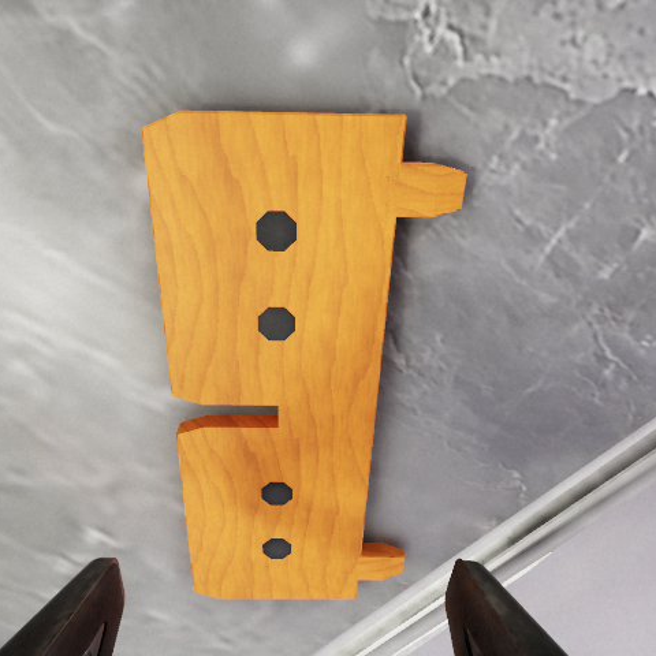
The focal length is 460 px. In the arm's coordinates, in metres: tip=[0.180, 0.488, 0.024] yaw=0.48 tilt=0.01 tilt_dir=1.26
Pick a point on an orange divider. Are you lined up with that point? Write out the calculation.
Orange divider: at (257, 215)
Where the gripper would land: (285, 491)
Gap right in the picture: about -0.005 m
Gap up in the picture: about 0.070 m
Picture right, in the arm's axes = (cos(yaw), sin(yaw)) = (cos(0.48), sin(0.48)) = (0.887, 0.462)
Picture up, in the arm's axes = (-sin(yaw), cos(yaw)) = (-0.462, 0.887)
Move = gap right * picture right + gap up * picture up = -0.005 * (0.887, 0.462) + 0.070 * (-0.462, 0.887) = (-0.037, 0.060) m
Target = tip + move = (0.180, 0.488) + (-0.037, 0.060) = (0.143, 0.548) m
Length of the move = sqrt((-0.037)^2 + 0.060^2) = 0.070 m
Lined up (within 0.02 m)? 0.070 >= 0.02, so no
